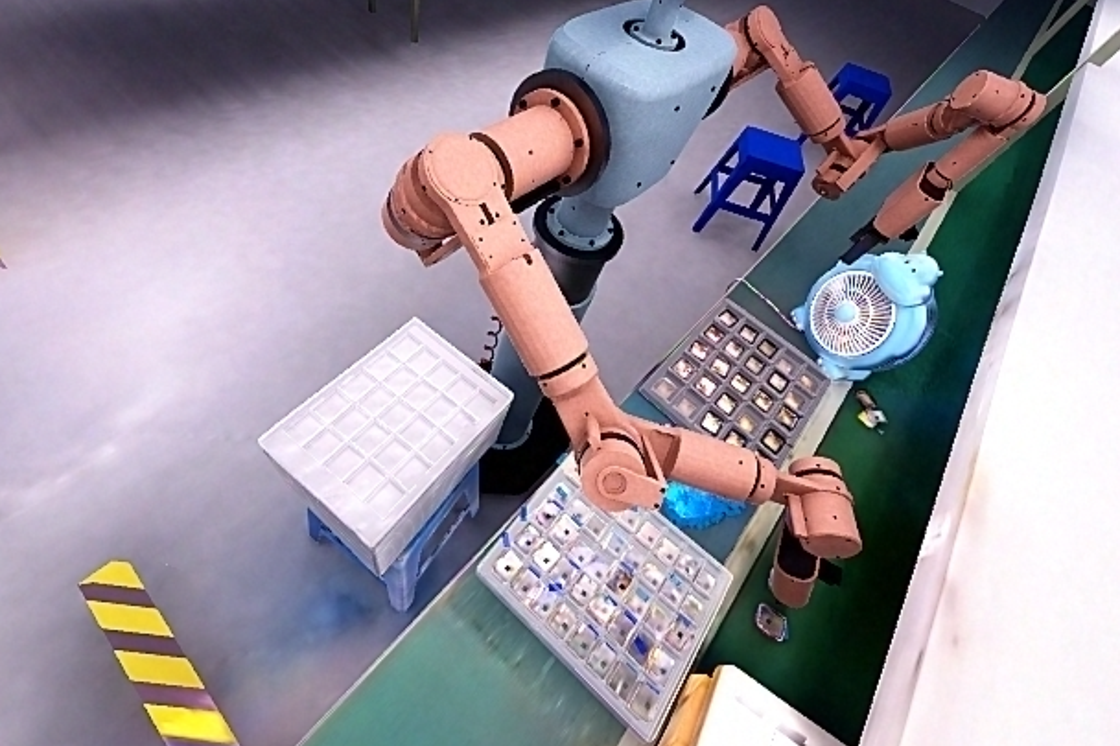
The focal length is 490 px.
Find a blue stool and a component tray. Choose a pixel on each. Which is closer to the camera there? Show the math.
Blue stool: pixel (758, 155), depth ~ 224.2 cm
Component tray: pixel (603, 544), depth ~ 78.5 cm
Compare the depths: 78.5 < 224.2
Closer: component tray
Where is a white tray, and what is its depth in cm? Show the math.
Location: (378, 441)
Edges: (315, 495), (454, 346)
Size in pixels = sqrt((454 - 315)**2 + (495 - 346)**2) = 204 px
Physical size ~ 39.3 cm
Distance = focal length * physical size / size in pixels = 490 * 39.3 / 204 = 94.4 cm
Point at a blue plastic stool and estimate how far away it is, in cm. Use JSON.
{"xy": [404, 588], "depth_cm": 118.2}
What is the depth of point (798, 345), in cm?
118.2
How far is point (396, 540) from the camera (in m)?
0.93
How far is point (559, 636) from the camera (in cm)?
70.5
